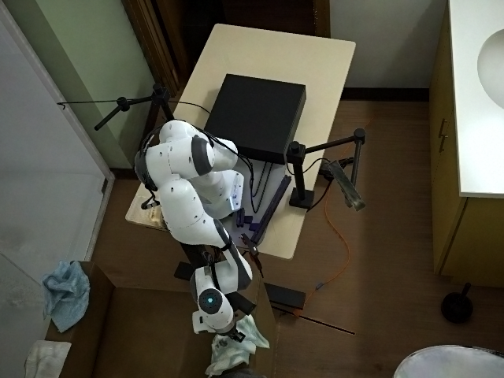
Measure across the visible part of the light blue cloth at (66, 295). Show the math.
True size ≈ 16.9 cm
Endpoints: (45, 297), (88, 294)
Size in pixels = √((88 − 45)² + (297 − 294)²) = 43 px
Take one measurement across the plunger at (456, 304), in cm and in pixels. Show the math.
True size ≈ 14.0 cm
Endpoints: (455, 292), (458, 323)
Size in pixels = √((458 − 455)² + (323 − 292)²) = 31 px
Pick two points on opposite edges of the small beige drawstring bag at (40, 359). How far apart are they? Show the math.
True size ≈ 13.6 cm
Endpoints: (26, 359), (65, 359)
Size in pixels = 65 − 26 = 39 px
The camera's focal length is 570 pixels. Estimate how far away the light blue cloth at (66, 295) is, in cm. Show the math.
Distance from the camera = focal length × true size ÷ size in pixels = 570 × 16.9 ÷ 43 = 224.0 cm
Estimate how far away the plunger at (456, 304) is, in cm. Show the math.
Distance from the camera = focal length × true size ÷ size in pixels = 570 × 14.0 ÷ 31 = 257.4 cm
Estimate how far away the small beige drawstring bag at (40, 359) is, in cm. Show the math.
Distance from the camera = focal length × true size ÷ size in pixels = 570 × 13.6 ÷ 39 = 198.8 cm
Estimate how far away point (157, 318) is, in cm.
227.7
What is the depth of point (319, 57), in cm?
254.1
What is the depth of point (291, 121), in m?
2.27
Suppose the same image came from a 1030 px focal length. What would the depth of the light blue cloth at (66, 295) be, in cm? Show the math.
Distance from the camera = focal length × true size ÷ size in pixels = 1030 × 16.9 ÷ 43 = 404.8 cm
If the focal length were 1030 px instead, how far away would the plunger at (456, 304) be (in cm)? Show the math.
Distance from the camera = focal length × true size ÷ size in pixels = 1030 × 14.0 ÷ 31 = 465.2 cm
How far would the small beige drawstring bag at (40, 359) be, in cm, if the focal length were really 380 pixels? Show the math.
Distance from the camera = focal length × true size ÷ size in pixels = 380 × 13.6 ÷ 39 = 132.5 cm
